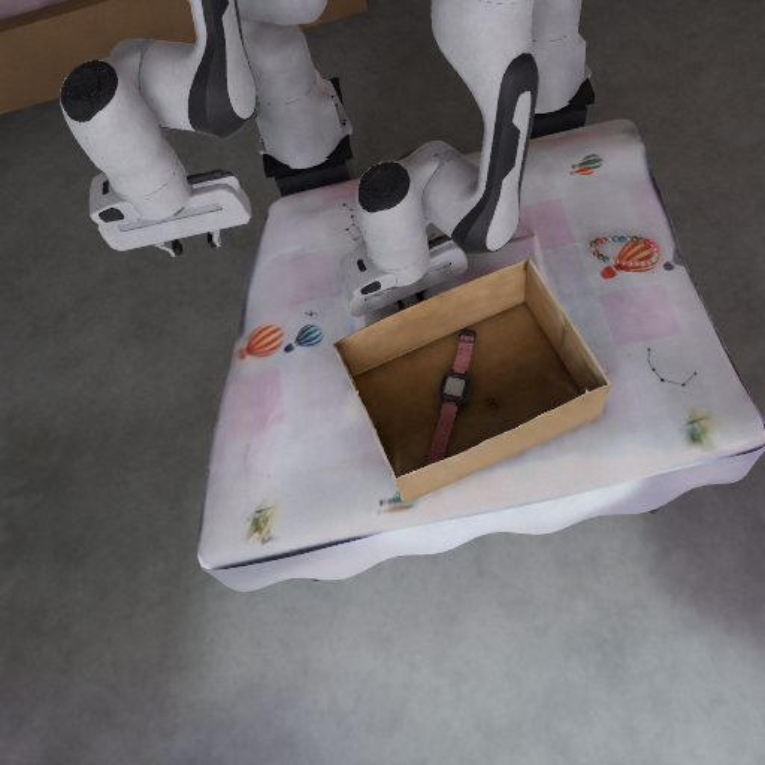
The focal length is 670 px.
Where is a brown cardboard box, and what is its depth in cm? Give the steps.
Position in the image: (552, 384)
Edges: (369, 422), (576, 329)
Size in pixels = √((576 - 369)² + (422 - 329)²) = 227 px
Physical size ≈ 34.0 cm
Depth = focal length · physical size / size in pixels = 670 · 34.0 / 227 = 100.4 cm
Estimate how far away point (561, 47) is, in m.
1.127
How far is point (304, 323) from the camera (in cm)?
113.6
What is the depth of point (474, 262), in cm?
113.6
